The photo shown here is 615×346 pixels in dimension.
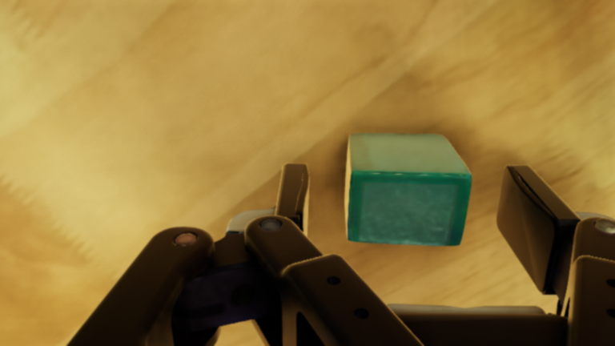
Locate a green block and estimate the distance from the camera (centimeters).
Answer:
(382,195), 14.8 centimeters

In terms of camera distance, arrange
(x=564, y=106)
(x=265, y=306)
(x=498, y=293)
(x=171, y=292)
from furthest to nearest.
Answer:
(x=498, y=293) > (x=564, y=106) > (x=265, y=306) > (x=171, y=292)

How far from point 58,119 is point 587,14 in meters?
0.17

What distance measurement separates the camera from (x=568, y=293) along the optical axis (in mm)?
103

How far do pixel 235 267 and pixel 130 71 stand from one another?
0.09 meters

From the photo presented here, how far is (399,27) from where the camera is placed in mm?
162

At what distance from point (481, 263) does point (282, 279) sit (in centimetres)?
12.0

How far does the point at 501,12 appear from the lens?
0.524ft

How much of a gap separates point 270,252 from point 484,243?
0.11m

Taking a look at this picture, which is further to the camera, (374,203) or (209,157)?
(209,157)

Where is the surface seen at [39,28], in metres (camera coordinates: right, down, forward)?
(-0.083, -0.045, 0.164)

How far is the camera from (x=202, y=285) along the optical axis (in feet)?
0.37

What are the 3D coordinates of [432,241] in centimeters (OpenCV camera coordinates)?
(3.7, 2.0, 15.4)

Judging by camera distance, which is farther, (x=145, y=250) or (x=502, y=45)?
(x=502, y=45)

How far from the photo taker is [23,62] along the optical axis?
0.17 metres

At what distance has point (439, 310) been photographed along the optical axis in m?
0.10

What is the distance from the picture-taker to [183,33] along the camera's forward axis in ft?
0.54

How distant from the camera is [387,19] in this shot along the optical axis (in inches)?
6.34
